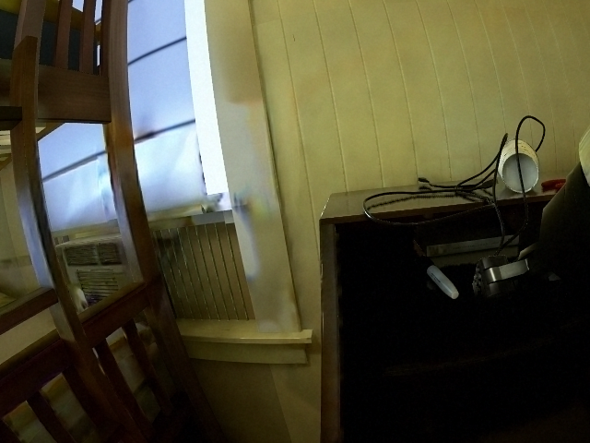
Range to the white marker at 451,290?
0.323 meters
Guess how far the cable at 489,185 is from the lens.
0.366 meters
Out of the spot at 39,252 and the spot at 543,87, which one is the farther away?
The spot at 543,87
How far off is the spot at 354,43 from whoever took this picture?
0.560 meters
